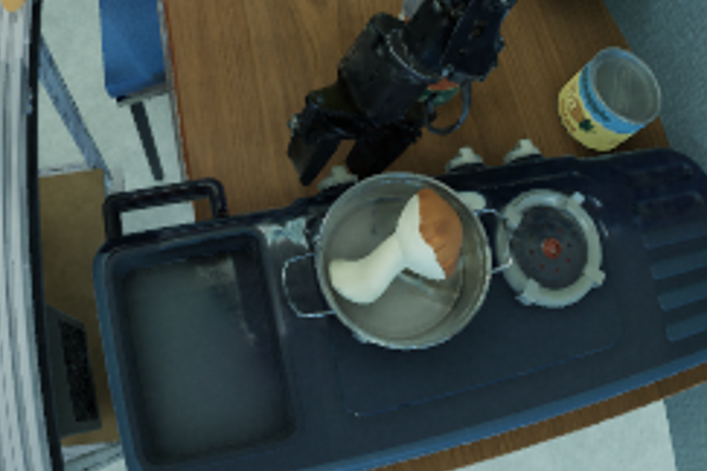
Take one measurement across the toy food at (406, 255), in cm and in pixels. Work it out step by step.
Actual size ≈ 7.4 cm
Edge pixels: (352, 301), (456, 215)
Apparent size = √((456 − 352)² + (301 − 215)²) = 135 px
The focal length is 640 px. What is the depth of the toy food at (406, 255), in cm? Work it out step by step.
Distance = focal length × actual size ÷ apparent size = 640 × 7.4 ÷ 135 = 35.1 cm
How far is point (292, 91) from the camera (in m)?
0.460
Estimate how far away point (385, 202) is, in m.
0.384
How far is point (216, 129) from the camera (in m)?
0.444
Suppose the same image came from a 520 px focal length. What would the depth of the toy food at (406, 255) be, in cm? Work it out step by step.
Distance = focal length × actual size ÷ apparent size = 520 × 7.4 ÷ 135 = 28.5 cm
